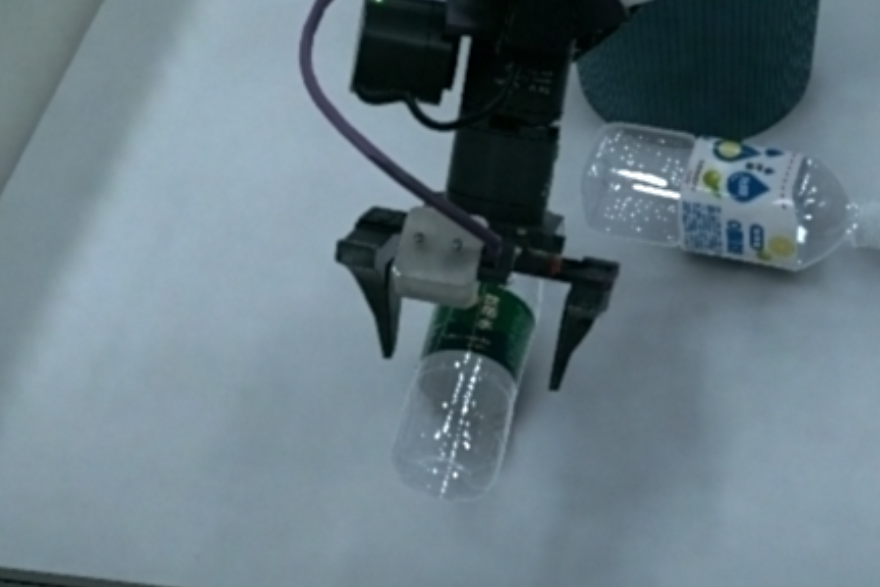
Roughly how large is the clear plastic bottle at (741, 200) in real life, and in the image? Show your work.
Physical size ≈ 18.2 cm
Endpoints: (582, 172), (863, 223)
Apparent size = √((863 - 582)² + (223 - 172)²) = 286 px
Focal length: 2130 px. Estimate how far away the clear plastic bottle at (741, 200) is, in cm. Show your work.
Distance = focal length × physical size / apparent size = 2130 × 18.2 / 286 = 135.5 cm
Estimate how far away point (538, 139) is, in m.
1.133
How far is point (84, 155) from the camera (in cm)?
147.7
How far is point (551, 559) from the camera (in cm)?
123.6
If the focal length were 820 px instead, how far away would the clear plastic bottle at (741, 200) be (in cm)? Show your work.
Distance = focal length × physical size / apparent size = 820 × 18.2 / 286 = 52.2 cm
